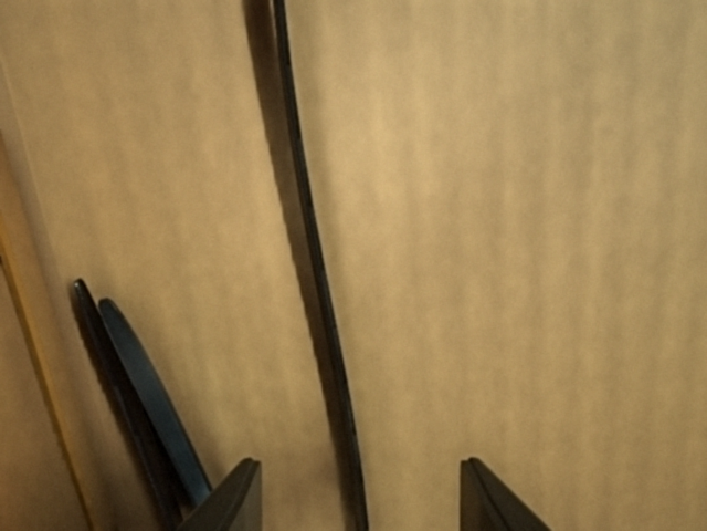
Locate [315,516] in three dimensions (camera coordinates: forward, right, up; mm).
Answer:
(115, -7, -48)

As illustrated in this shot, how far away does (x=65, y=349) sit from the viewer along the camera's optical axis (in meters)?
0.104

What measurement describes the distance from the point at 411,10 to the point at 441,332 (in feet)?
0.167

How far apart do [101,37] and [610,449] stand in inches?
4.29

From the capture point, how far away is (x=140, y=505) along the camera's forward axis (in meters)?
0.115

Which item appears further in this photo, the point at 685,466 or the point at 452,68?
the point at 685,466

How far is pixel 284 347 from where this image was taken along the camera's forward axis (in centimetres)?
10.3

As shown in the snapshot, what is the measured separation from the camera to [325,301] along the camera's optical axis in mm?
95

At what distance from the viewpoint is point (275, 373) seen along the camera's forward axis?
10.5 cm

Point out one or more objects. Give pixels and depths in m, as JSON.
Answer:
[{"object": "zip tie", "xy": [289, 84], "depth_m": 0.083}]

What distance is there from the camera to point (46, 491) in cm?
9.9

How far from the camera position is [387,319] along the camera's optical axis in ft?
0.330

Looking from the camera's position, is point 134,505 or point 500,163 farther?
point 134,505

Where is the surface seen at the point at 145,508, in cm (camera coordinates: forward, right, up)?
(11.5, -4.0, -4.7)

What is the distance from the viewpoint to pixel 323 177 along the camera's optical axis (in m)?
0.093

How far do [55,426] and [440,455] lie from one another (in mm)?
67

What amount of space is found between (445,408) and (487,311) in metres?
0.020
